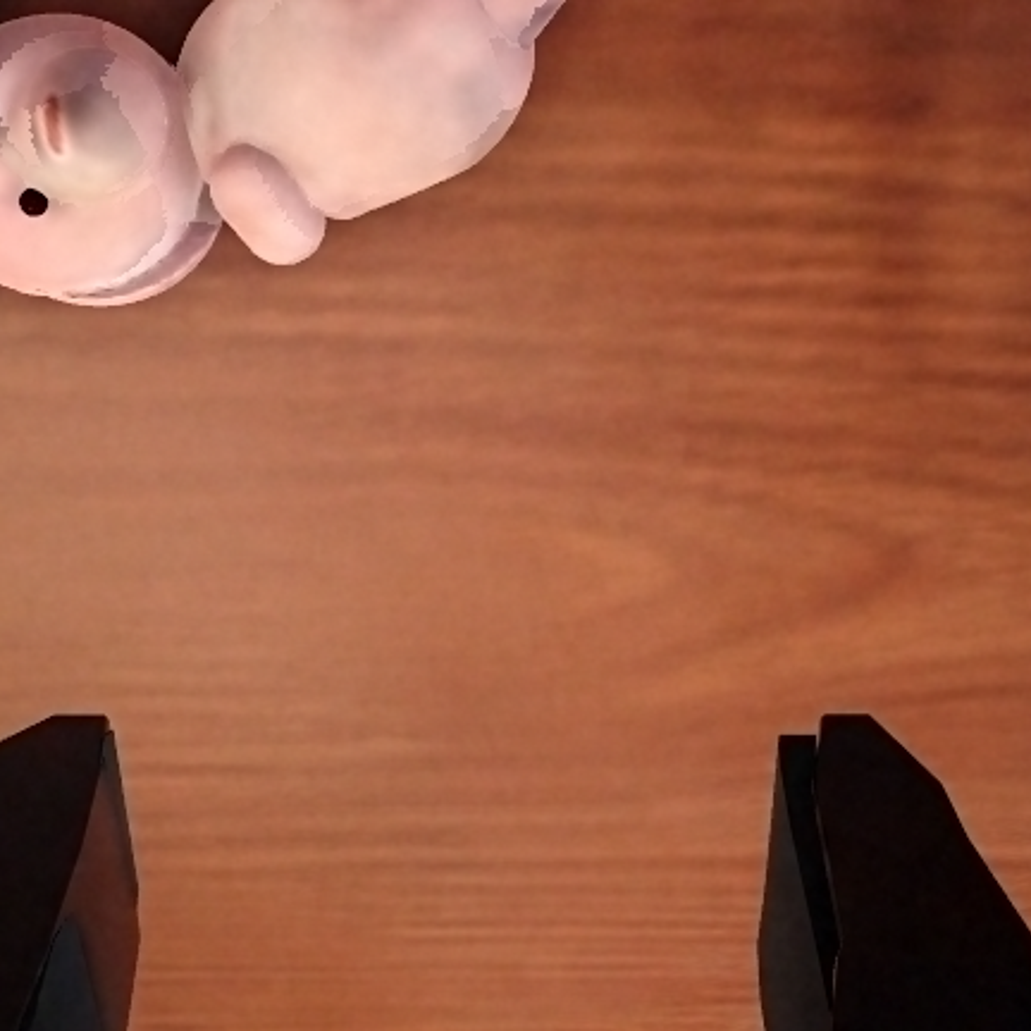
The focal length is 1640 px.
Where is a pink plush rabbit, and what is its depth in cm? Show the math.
Pixel: (82, 149)
Edge pixels: (144, 42), (144, 298)
Span in the image = 298 - 42 = 256 px
Actual span ≈ 2.9 cm
Distance = focal length · actual span / span in the image = 1640 · 2.9 / 256 = 18.6 cm
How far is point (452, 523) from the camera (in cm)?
24.2
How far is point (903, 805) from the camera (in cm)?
12.4
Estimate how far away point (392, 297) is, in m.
0.221
